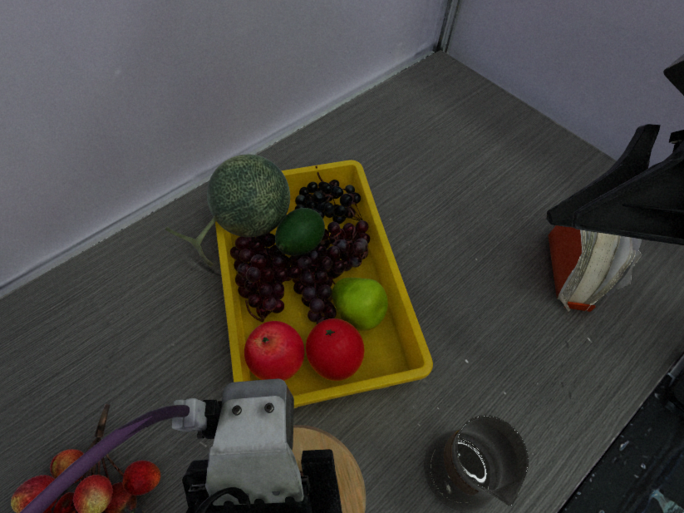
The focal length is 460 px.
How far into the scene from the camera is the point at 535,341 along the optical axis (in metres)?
0.677

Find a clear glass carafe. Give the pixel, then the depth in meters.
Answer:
(483, 442), 0.580 meters

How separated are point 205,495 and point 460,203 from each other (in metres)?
0.640

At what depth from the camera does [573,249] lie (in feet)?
2.173

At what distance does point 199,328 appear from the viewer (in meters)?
0.662

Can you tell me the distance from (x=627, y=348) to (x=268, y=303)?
517 millimetres

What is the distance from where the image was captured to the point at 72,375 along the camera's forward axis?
616mm

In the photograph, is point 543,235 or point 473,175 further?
point 473,175

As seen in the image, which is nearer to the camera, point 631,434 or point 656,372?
point 631,434

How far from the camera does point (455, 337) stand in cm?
67.4

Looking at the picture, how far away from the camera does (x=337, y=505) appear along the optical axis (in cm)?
31.6

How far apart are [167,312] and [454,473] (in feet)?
1.453

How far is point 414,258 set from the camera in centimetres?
74.2

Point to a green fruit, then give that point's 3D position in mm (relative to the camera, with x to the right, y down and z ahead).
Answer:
[355,298], at (17, 57, 620)

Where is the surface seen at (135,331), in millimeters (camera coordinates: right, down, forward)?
(-299, 108, 654)

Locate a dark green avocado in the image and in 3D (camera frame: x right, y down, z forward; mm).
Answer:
[307, 234], at (-50, -31, 649)

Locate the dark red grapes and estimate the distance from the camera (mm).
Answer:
(245, 277), 662 mm

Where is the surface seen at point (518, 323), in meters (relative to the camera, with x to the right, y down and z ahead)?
(0.260, 0.098, 0.692)

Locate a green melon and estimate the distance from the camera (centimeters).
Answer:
(258, 185), 62.8 centimeters

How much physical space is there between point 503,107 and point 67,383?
913 mm

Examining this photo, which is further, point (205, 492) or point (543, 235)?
point (543, 235)

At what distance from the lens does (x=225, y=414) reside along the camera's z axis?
0.280 m

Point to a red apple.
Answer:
[264, 347]
